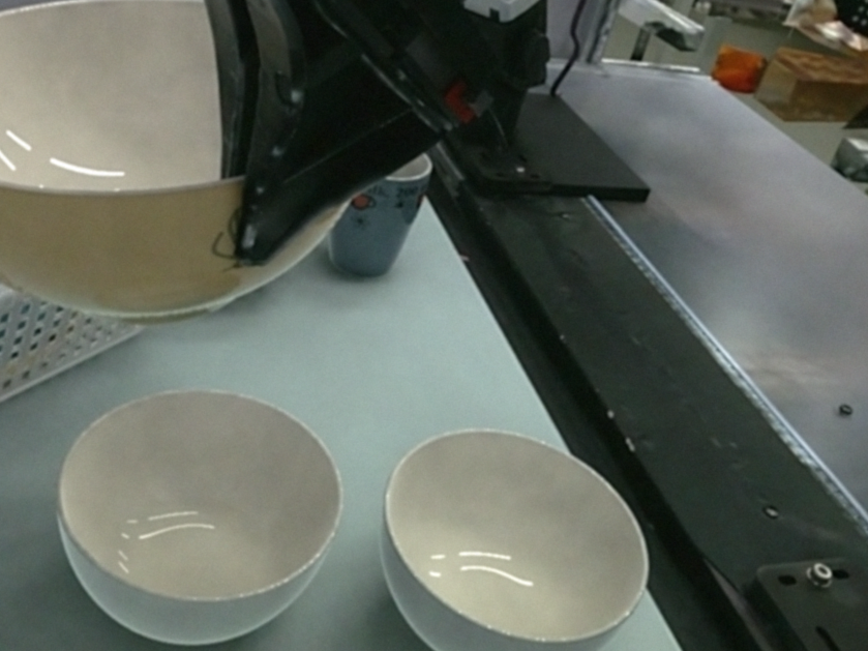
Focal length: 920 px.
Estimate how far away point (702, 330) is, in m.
0.697
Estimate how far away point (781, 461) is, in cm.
58.4
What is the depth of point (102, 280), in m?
0.298
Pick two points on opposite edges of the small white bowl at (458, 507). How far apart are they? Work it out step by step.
Physical span ≈ 11.8 cm
Edge pixels: (389, 477), (620, 631)
Span in the image = √((620 - 389)² + (631 - 477)²) = 278 px
